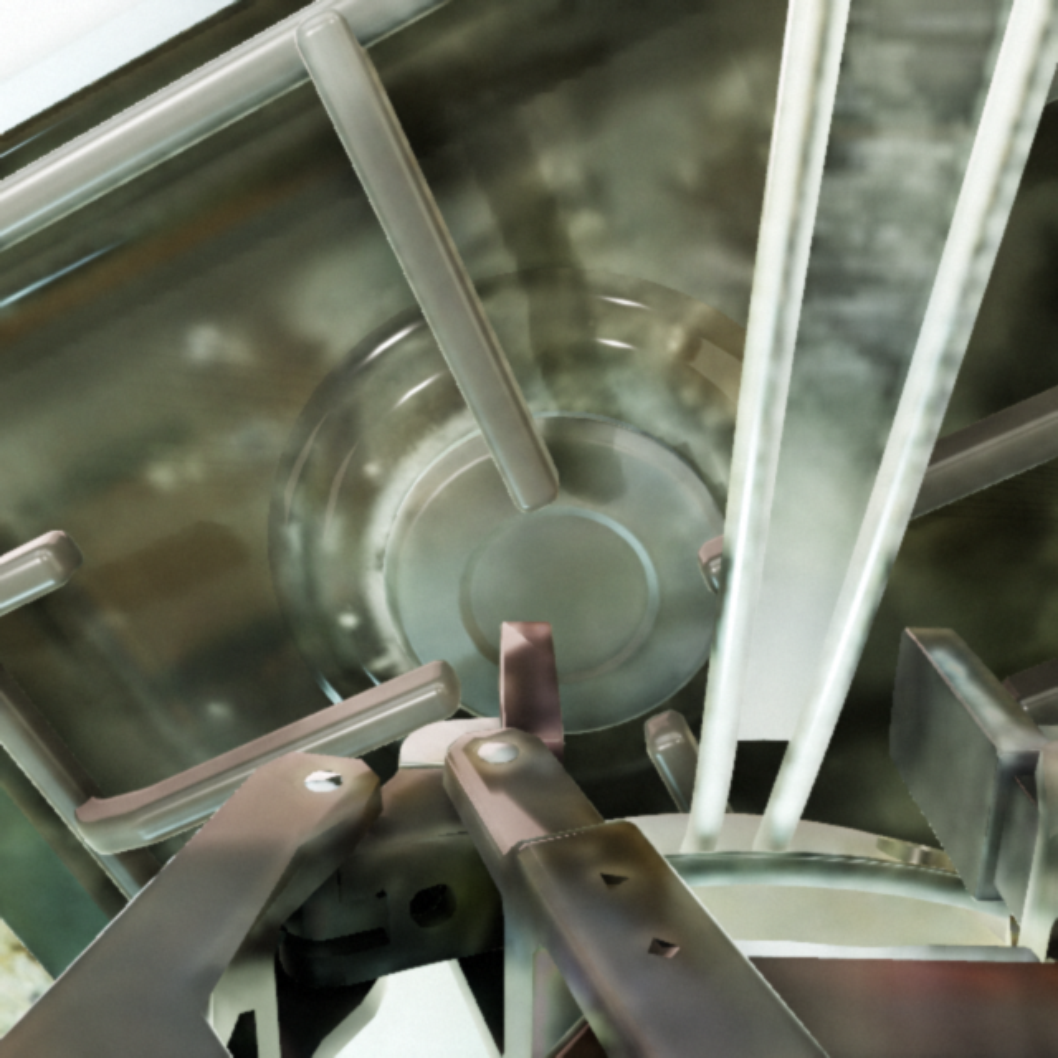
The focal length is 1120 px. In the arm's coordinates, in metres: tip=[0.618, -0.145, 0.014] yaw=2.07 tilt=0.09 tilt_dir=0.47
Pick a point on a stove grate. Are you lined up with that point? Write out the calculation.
Stove grate: pixel (305, 52)
Going straight down, the gripper lands at: (665, 496)
Gap right in the picture ≈ -0.066 m
Gap up in the picture ≈ 0.086 m
Picture right, in the arm's axes = (cos(yaw), sin(yaw)) = (cos(2.07), sin(2.07)) = (-0.479, 0.878)
Picture up, in the arm's axes = (-sin(yaw), cos(yaw)) = (-0.878, -0.479)
Move = gap right · picture right + gap up · picture up = -0.066 · (-0.479, 0.878) + 0.086 · (-0.878, -0.479) = (-0.044, -0.099) m
Goal = tip + move = (0.618, -0.145) + (-0.044, -0.099) = (0.574, -0.244) m
Distance to move = √((-0.044)² + (-0.099)²) = 0.108 m
Lined up (within 0.02 m)? 0.108 ≥ 0.02, so no
